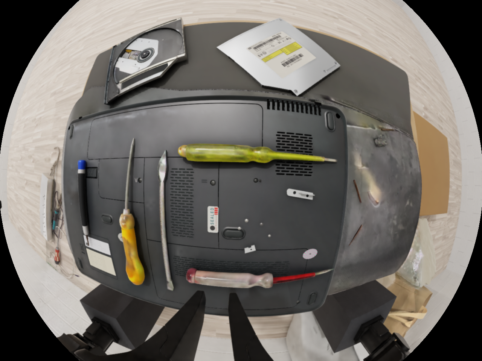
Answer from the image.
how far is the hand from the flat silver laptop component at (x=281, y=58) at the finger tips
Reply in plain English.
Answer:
roughly 26.2 cm
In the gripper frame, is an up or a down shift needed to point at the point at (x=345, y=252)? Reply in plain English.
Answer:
To aim directly at the point at (x=345, y=252), the end effector must shift, in its own frame, down.
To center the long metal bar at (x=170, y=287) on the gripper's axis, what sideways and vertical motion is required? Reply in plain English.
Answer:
It's 6.2 cm to the left and 5.8 cm down.
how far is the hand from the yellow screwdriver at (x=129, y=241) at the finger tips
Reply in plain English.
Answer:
roughly 10.8 cm
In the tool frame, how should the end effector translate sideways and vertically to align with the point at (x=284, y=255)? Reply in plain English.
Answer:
In the gripper's own frame, pointing the fingers straight at the point at (x=284, y=255) calls for a shift of 5.6 cm to the right and 1.4 cm down.
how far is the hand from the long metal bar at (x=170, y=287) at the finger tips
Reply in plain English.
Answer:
roughly 9.8 cm
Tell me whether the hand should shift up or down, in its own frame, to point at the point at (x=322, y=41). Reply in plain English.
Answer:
To aim directly at the point at (x=322, y=41), the end effector must shift, in its own frame, up.
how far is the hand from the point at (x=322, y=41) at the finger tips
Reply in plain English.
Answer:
roughly 34.2 cm
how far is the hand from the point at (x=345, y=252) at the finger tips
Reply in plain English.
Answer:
roughly 19.0 cm
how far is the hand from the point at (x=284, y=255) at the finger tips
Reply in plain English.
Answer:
roughly 8.4 cm
